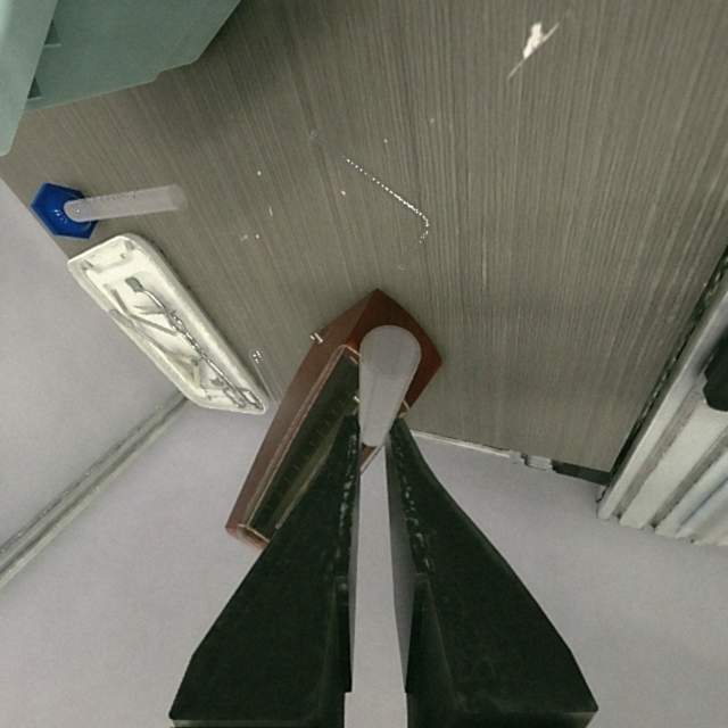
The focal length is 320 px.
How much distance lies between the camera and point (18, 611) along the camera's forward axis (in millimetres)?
420

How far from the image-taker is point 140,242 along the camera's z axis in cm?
34.3

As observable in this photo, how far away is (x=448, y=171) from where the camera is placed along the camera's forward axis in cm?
19.2

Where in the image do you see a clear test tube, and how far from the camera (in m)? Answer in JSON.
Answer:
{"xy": [398, 362], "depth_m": 0.076}

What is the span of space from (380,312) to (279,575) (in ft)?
0.70

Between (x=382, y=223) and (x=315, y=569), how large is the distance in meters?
0.22

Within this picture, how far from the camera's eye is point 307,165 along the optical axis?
0.23 meters

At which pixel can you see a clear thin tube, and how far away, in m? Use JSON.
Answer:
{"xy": [317, 138], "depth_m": 0.205}

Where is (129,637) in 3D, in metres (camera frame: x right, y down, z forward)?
(-0.274, 0.320, 0.369)

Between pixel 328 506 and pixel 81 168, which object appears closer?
pixel 328 506

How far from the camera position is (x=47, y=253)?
0.47 m

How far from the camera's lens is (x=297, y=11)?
0.565 feet

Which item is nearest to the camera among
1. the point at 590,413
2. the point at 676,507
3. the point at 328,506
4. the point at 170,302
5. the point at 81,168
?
the point at 328,506

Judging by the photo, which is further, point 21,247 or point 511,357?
point 21,247

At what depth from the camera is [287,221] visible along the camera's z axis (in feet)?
0.87

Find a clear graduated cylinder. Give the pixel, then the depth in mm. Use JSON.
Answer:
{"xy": [82, 217], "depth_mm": 328}

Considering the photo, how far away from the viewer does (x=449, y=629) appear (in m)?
0.06

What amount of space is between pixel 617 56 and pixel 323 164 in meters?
0.16

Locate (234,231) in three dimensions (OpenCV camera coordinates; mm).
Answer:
(-121, -124, 296)

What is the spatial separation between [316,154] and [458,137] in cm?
9.6
